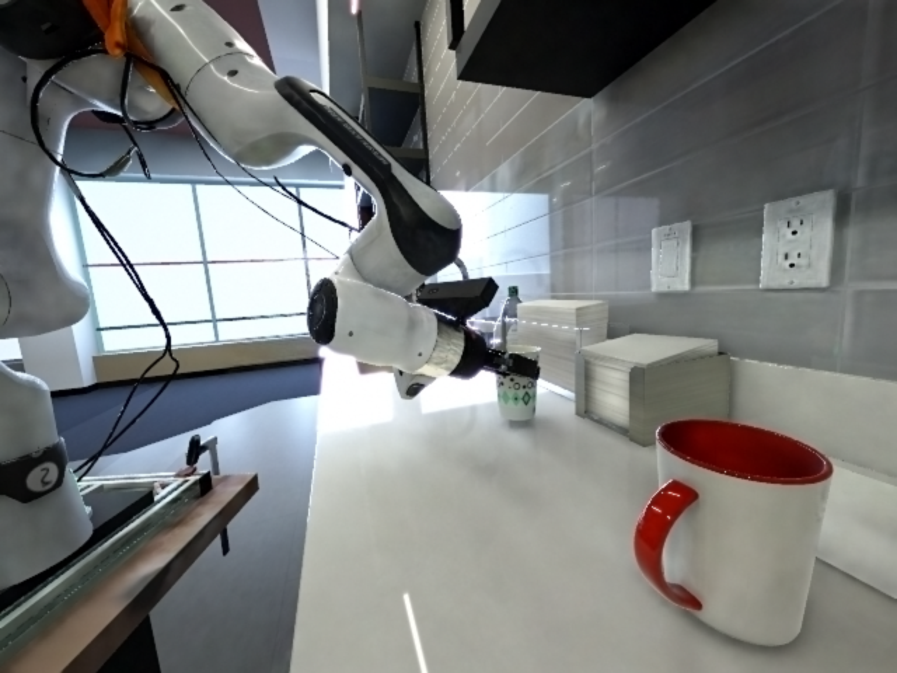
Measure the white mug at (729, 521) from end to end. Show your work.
Real size: about 13.5 cm
Opposite edges: (708, 625), (749, 426)
Size in the image = sqrt((749 - 708)^2 + (625 - 426)^2) = 203 px
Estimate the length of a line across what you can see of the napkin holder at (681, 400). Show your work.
Real size: about 11.0 cm
Opposite edges: (652, 366), (652, 445)
Size in the image = 445 - 366 = 79 px
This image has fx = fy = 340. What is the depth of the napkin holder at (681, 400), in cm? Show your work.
Depth = focal length * real size / size in the image = 340 * 11.0 / 79 = 47.3 cm
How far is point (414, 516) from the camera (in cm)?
34.8
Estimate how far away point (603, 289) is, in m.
0.739
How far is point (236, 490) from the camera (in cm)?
68.0
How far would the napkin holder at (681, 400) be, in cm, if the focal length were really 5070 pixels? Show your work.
Depth = focal length * real size / size in the image = 5070 * 11.0 / 79 = 705.9 cm
